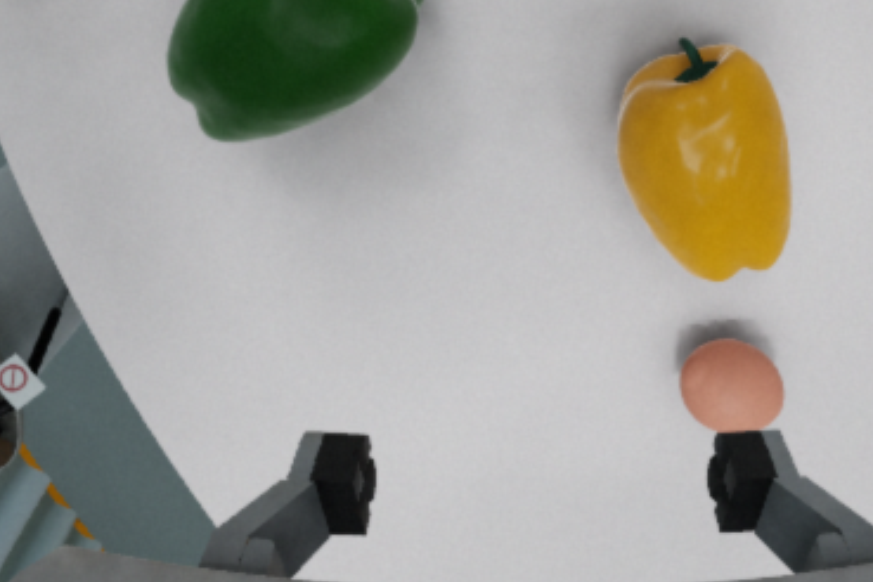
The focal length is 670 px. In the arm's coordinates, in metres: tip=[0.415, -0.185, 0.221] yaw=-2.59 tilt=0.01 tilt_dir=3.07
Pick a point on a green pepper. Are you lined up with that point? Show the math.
Green pepper: at (285, 62)
Going straight down, the gripper lands at: (527, 155)
Error right in the picture ≈ -0.082 m
Error up in the picture ≈ 0.068 m
Picture right, in the arm's axes = (cos(yaw), sin(yaw)) = (cos(-2.59), sin(-2.59)) = (-0.852, -0.524)
Picture up, in the arm's axes = (-sin(yaw), cos(yaw)) = (0.524, -0.852)
Move = error right × picture right + error up × picture up = -0.082 × (-0.852, -0.524) + 0.068 × (0.524, -0.852) = (0.105, -0.015) m
New position = tip + move = (0.415, -0.185) + (0.105, -0.015) = (0.520, -0.200) m
Length of the move = √(0.105² + (-0.015)²) = 0.106 m
Lined up (within 0.02 m)? 0.106 ≥ 0.02, so no
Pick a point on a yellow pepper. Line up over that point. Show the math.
Yellow pepper: at (729, 171)
Going straight down, the gripper lands at: (527, 155)
Error right in the picture ≈ 0.074 m
Error up in the picture ≈ 0.023 m, after correcting for the viewing angle (in raw pixels, the point is below the landing spot)
Picture right, in the arm's axes = (cos(yaw), sin(yaw)) = (cos(-2.59), sin(-2.59)) = (-0.852, -0.524)
Picture up, in the arm's axes = (-sin(yaw), cos(yaw)) = (0.524, -0.852)
Move = error right × picture right + error up × picture up = 0.074 × (-0.852, -0.524) + 0.023 × (0.524, -0.852) = (-0.051, -0.058) m
New position = tip + move = (0.415, -0.185) + (-0.051, -0.058) = (0.364, -0.243) m
Length of the move = √((-0.051)² + (-0.058)²) = 0.077 m
Lined up already (within 0.02 m)? 0.077 ≥ 0.02, so no
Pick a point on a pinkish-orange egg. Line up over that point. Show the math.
Pinkish-orange egg: at (741, 384)
Going straight down, the gripper lands at: (527, 155)
Error right in the picture ≈ 0.110 m
Error up in the picture ≈ -0.103 m
Picture right, in the arm's axes = (cos(yaw), sin(yaw)) = (cos(-2.59), sin(-2.59)) = (-0.852, -0.524)
Picture up, in the arm's axes = (-sin(yaw), cos(yaw)) = (0.524, -0.852)
Move = error right × picture right + error up × picture up = 0.110 × (-0.852, -0.524) + (-0.103) × (0.524, -0.852) = (-0.148, 0.030) m
New position = tip + move = (0.415, -0.185) + (-0.148, 0.030) = (0.267, -0.155) m
Length of the move = √((-0.148)² + 0.030²) = 0.151 m
Lined up already (within 0.02 m)? 0.151 ≥ 0.02, so no
